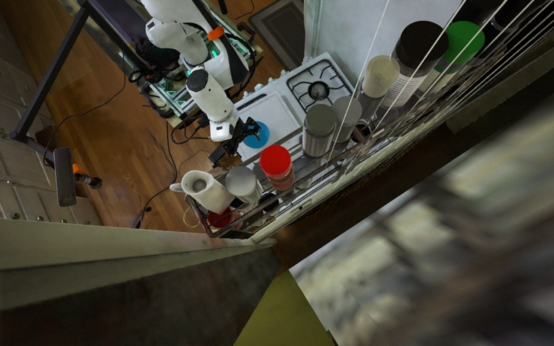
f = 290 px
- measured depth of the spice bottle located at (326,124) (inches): 16
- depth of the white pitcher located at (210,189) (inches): 16
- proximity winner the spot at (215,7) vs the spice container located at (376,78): spice container located at (376,78)
